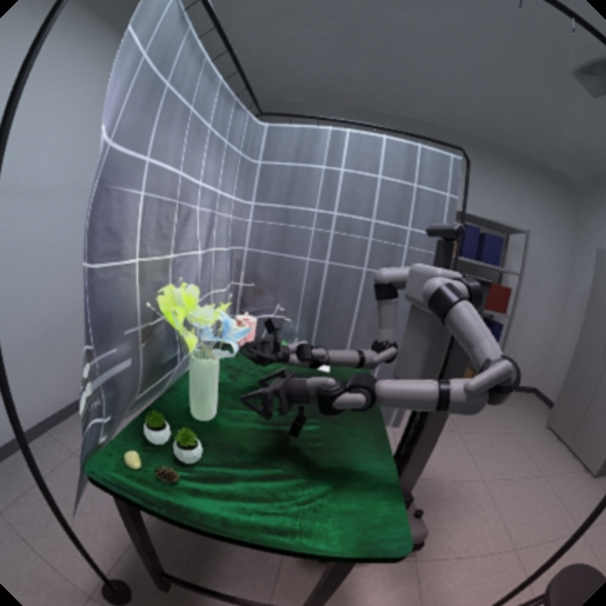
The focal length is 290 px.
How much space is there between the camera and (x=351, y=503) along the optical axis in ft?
1.550

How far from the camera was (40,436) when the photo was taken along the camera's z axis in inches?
40.40

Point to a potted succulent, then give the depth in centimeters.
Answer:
(191,454), 49.5 centimeters

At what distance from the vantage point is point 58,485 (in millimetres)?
812

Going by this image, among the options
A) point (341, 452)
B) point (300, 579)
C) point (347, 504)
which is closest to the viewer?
point (347, 504)

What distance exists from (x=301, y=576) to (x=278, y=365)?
0.913 m

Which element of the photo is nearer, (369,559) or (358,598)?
(369,559)

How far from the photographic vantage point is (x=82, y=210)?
123.6 centimetres

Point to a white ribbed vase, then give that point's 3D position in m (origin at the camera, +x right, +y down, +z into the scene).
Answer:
(204, 405), at (-0.242, 0.253, 0.647)

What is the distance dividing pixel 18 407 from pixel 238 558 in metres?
1.346

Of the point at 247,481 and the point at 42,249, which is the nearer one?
the point at 247,481

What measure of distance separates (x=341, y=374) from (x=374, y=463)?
0.501 metres

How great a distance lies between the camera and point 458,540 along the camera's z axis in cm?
92.1

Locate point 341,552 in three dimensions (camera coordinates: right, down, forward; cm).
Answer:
(6.6, 42.4, 35.1)

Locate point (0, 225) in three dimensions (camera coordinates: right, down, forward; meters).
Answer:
(-1.366, -0.346, 0.729)

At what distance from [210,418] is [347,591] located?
932 millimetres

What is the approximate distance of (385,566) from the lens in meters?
0.821

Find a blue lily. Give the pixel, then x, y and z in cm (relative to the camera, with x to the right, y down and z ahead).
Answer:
[228, 338], at (-16.4, 7.9, 60.9)

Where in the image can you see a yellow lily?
(188, 294)

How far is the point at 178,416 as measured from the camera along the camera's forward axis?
65.6cm

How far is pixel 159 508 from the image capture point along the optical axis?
370mm
